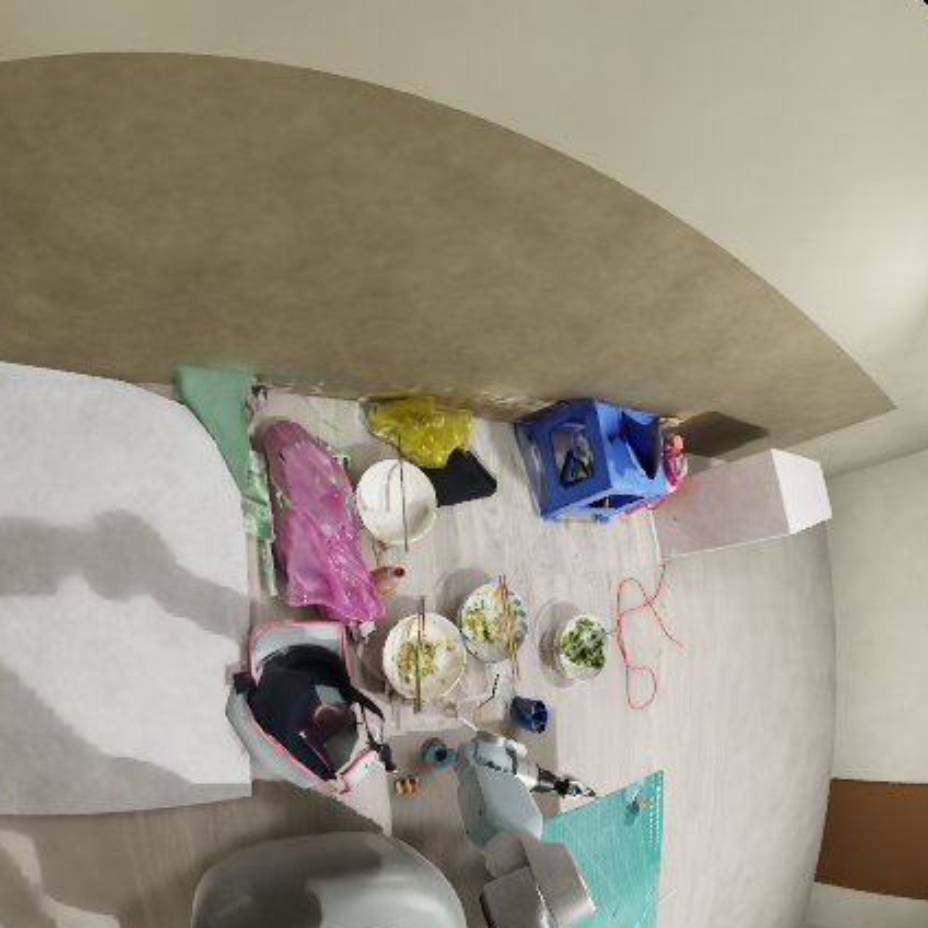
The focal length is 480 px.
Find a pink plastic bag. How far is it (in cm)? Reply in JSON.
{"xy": [311, 517], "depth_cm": 93.2}
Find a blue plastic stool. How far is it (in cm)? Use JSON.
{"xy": [616, 473], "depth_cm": 112.6}
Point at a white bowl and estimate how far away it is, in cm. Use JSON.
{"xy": [454, 657], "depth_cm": 108.4}
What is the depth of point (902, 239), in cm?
45.3
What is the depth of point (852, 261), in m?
0.548
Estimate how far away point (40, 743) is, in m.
0.681
